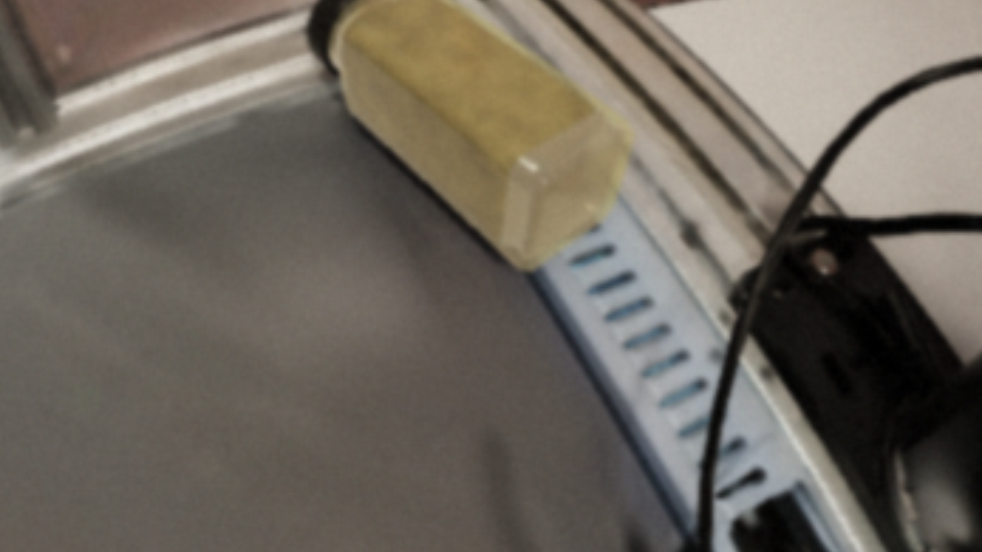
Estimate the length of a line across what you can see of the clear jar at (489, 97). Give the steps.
Physical size ≈ 5.5 cm
Endpoints: (419, 173), (531, 53)
Size in the image = √((531 - 419)² + (173 - 53)²) = 164 px
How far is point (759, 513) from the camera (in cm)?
17.8
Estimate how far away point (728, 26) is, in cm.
30.6
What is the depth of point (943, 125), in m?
0.267
